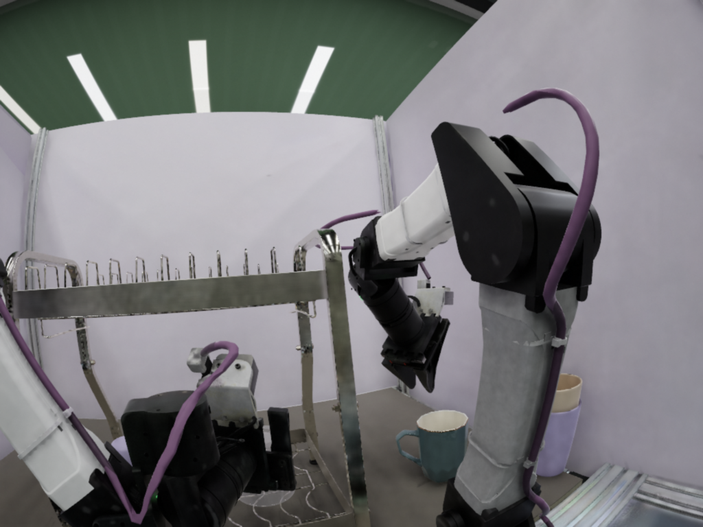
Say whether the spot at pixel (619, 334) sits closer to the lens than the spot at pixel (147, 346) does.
yes
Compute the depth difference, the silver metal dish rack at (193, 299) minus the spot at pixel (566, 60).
Estimated -11.7 centimeters.
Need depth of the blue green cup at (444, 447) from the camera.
Estimated at 42.9 centimeters.
